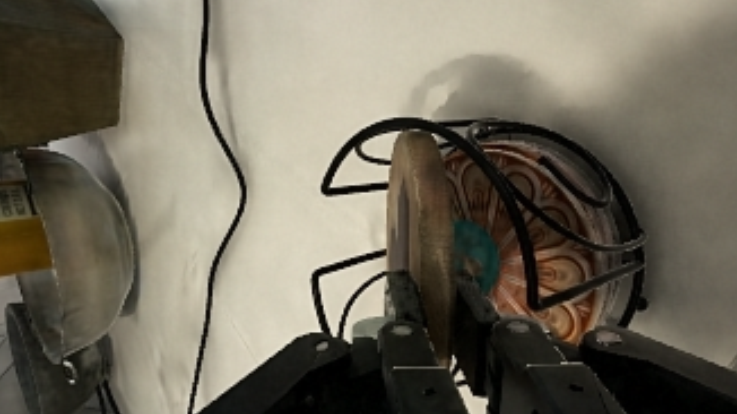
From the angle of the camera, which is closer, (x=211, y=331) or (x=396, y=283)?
(x=396, y=283)

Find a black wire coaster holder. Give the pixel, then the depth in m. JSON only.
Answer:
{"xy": [536, 304], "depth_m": 0.155}

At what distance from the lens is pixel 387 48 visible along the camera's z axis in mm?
298

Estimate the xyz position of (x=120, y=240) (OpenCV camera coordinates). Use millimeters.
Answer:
(-297, 42, 631)

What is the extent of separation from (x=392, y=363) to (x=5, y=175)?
2.530 feet

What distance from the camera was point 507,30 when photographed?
0.244m

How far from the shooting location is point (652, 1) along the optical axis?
20.1cm

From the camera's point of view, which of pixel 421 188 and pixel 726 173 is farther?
pixel 726 173

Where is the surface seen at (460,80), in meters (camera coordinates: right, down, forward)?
(0.044, -0.061, 0.266)

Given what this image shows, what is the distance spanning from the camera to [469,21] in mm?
258

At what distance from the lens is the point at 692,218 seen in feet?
0.654

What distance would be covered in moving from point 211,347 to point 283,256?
0.639 ft

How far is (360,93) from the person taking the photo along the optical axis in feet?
1.047

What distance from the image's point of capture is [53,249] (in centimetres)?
54.8

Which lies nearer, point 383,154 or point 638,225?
point 638,225

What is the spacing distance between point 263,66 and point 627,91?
25.6 cm

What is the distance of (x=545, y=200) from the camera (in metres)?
0.206

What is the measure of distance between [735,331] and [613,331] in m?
0.105

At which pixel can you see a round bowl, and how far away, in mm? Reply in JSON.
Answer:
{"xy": [75, 245], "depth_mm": 567}
